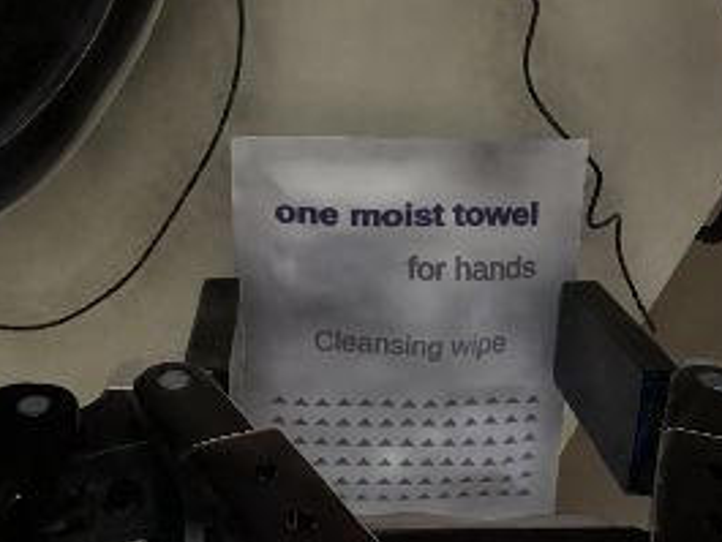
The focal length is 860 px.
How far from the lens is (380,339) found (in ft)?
0.551

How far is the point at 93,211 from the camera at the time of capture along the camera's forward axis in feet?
0.632

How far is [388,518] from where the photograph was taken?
10.3cm

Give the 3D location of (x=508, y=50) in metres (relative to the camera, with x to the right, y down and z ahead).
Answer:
(0.032, -0.049, 0.188)

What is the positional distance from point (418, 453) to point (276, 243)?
0.170ft

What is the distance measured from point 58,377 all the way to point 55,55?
0.100m

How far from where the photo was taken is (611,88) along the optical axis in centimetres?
19.4

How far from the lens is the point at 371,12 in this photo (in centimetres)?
18.2

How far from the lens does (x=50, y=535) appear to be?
11.5 cm

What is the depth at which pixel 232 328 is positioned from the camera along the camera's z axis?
143 mm

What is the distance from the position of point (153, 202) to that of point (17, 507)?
0.088 meters

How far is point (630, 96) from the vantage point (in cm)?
19.6

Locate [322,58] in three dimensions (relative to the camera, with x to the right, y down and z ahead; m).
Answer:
(-0.009, -0.047, 0.185)

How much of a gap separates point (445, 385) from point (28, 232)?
0.329ft

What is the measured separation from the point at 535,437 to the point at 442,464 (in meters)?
0.019

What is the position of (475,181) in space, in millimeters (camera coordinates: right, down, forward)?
(21, -17, 159)

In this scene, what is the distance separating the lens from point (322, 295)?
0.535 ft
